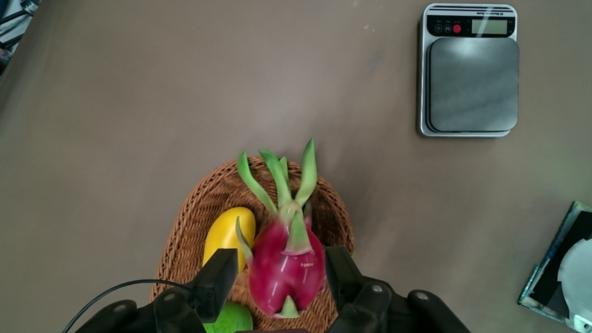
(1) Camera-to-spot at pixel (x=463, y=186) range?
Solution: 33.0 cm.
(2) Range to the electronic scale near (x=454, y=77)?
Solution: 29.2 cm.
(3) Is the spot at pixel (x=253, y=313) further back in the scene than the pink dragon fruit near (x=291, y=263)? Return a boolean.
Solution: True
(4) what's the real distance the pink dragon fruit near (x=291, y=263) to the spot at pixel (x=194, y=135)
Solution: 25.0 cm.
(5) Not the pixel distance, the real one: how far is the electronic scale near (x=454, y=77) from the spot at pixel (x=253, y=313)?
Solution: 48.3 cm.
